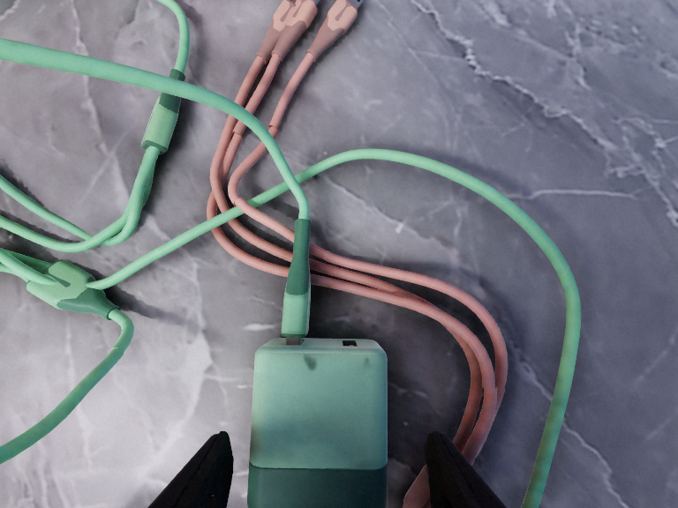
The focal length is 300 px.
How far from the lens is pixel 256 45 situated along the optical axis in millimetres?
130

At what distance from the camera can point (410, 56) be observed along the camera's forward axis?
0.427ft

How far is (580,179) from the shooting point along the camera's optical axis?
0.403 feet

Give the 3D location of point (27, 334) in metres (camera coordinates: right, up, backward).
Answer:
(-0.118, -0.031, -0.113)

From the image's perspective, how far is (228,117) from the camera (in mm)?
121

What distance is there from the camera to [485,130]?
0.12 metres

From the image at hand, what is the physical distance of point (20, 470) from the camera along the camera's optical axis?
0.11 metres

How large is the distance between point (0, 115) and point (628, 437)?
0.28 m

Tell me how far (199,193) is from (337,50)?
0.281 feet

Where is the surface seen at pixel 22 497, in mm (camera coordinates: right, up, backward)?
(-112, -86, -106)

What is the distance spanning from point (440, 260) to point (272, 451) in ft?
0.28

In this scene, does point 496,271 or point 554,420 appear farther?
point 496,271

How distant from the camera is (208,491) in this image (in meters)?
0.08

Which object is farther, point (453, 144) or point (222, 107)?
point (453, 144)

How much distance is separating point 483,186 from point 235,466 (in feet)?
0.42

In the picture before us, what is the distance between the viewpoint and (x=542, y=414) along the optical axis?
11.0 centimetres
